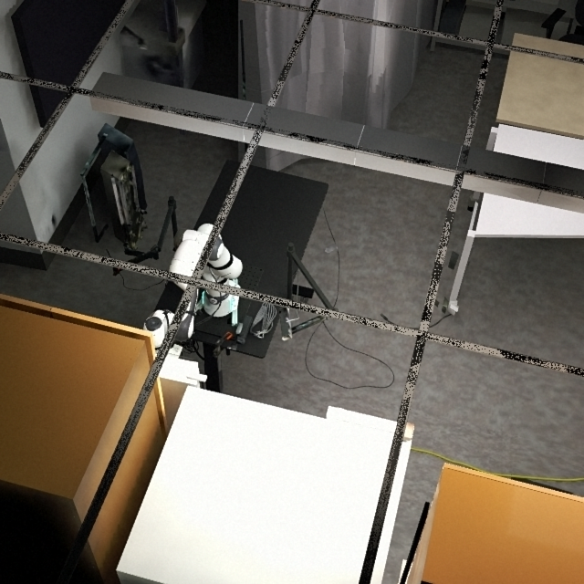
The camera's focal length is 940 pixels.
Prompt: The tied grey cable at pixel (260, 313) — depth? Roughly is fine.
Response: 4.6 m

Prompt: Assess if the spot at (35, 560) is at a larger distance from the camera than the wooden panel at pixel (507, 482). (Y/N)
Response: Y

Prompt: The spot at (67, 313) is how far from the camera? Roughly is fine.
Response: 3.1 m

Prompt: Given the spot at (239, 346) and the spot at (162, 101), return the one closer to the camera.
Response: the spot at (162, 101)

